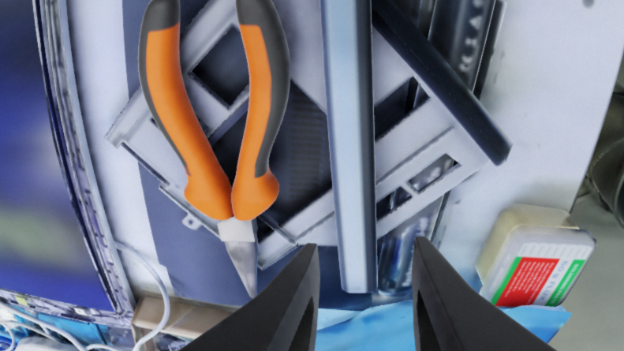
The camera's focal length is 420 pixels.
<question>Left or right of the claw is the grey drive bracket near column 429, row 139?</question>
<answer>Right</answer>
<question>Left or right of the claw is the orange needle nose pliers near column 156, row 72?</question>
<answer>Left</answer>
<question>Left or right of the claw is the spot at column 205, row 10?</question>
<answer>Left</answer>
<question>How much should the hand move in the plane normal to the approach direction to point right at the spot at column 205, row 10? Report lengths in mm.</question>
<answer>65 millimeters left; 57 millimeters up</answer>
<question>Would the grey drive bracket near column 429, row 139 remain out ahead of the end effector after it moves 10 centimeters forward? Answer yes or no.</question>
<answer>No</answer>
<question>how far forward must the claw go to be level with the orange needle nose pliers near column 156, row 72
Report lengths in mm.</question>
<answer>50 millimeters</answer>
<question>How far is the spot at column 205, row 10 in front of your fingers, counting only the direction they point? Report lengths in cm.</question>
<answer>7.2 centimeters</answer>
